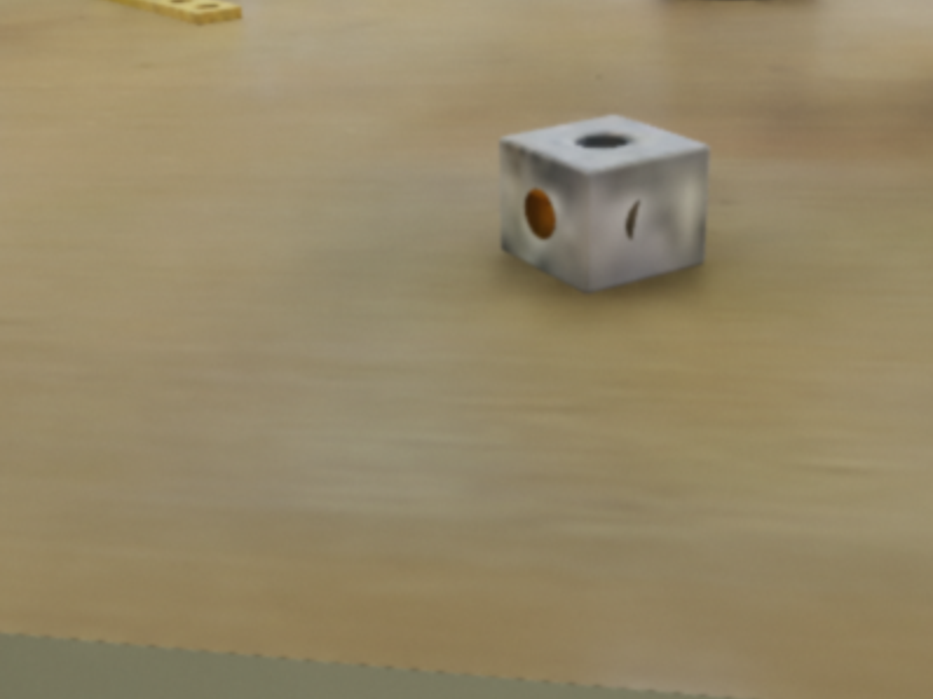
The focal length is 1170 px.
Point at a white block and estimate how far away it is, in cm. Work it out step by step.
Location: (631, 186)
Endpoints: (499, 204), (707, 204)
Size in pixels = 707 − 499 = 208 px
True size ≈ 4.1 cm
Depth = focal length × true size ÷ size in pixels = 1170 × 4.1 ÷ 208 = 23.1 cm
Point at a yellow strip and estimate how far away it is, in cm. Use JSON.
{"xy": [148, 3], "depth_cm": 59.6}
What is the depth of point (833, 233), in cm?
24.6
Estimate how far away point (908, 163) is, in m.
0.288
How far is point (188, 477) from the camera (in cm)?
17.1
